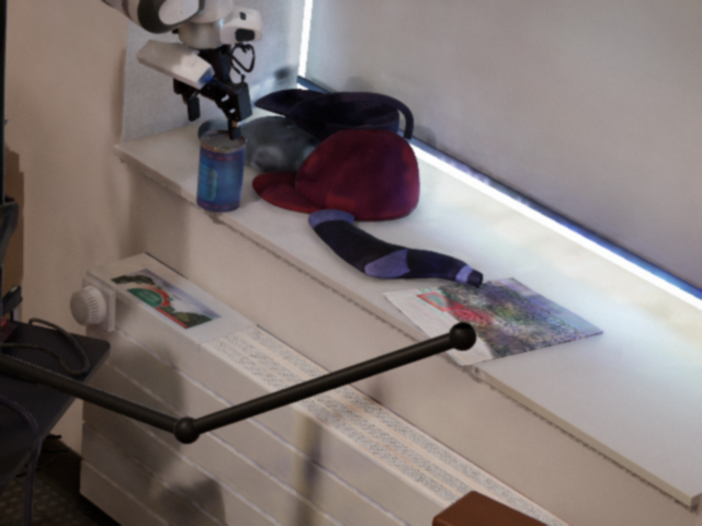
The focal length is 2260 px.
What's the distance to the dark red cap at (380, 189) from the camera position? Round it. Around 12 feet.
What depth would a depth sensor at the camera report for the dark curved cloth at (400, 266)? Round it. Around 12 feet.
What's the range from the camera to the blue cylindrical container at (219, 176)? Round it. Around 12 feet.
